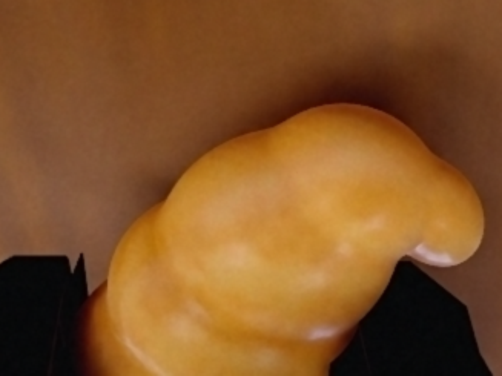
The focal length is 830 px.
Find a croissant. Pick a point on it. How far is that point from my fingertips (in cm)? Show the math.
Where the fingertips would meet: at (208, 316), depth ≈ 10.0 cm
Croissant: at (297, 250), depth ≈ 7.2 cm
Ahead = object depth − fingertip depth = 7.2 − 10.0 = -2.8 cm
Right of the fingertips ≈ 0.8 cm
Down from the fingertips ≈ -1.2 cm
Straight-line distance = √(ahead² + right² + down²) = √((-2.8)² + 0.8² + (-1.2)²) = 3.1 cm
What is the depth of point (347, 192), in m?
0.07
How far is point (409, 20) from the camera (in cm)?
9.5
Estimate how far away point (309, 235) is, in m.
0.07
